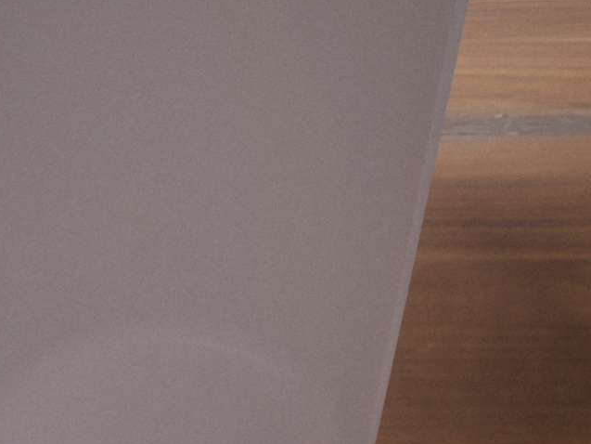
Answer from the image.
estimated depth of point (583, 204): 34 cm
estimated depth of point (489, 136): 38 cm
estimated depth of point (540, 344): 28 cm
